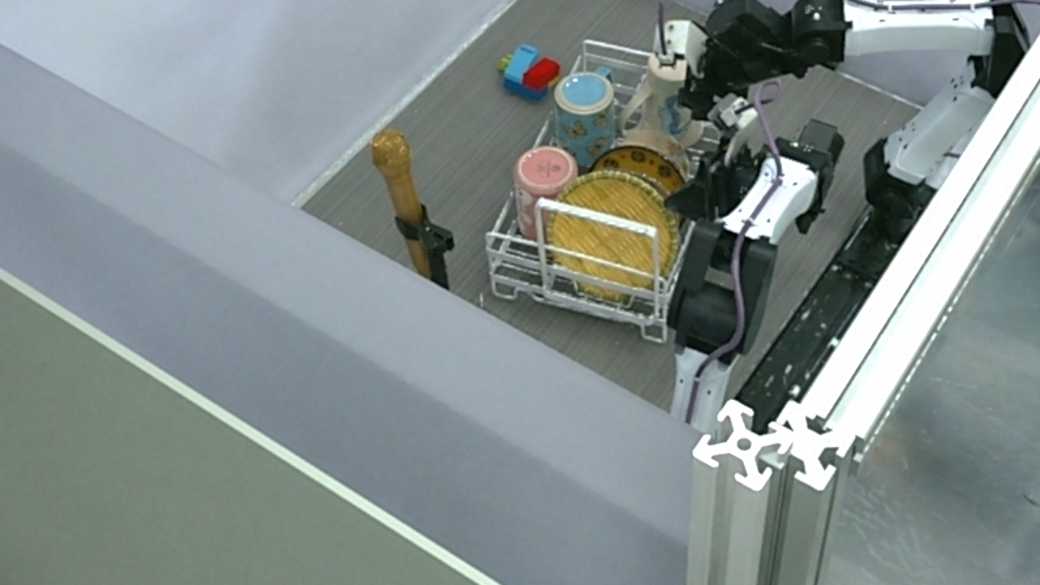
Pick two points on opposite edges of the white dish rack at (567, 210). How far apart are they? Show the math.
Actual size ≈ 16.8 cm
Edge pixels: (538, 247), (659, 278)
Apparent size = √((659 - 538)² + (278 - 247)²) = 125 px
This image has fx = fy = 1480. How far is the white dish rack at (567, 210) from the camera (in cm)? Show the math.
Distance from the camera = focal length × actual size / apparent size = 1480 × 16.8 / 125 = 198.9 cm
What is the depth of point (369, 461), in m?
1.19
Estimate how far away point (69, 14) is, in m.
1.68
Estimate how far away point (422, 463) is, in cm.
112.4
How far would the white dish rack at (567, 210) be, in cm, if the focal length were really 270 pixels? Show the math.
Distance from the camera = focal length × actual size / apparent size = 270 × 16.8 / 125 = 36.3 cm
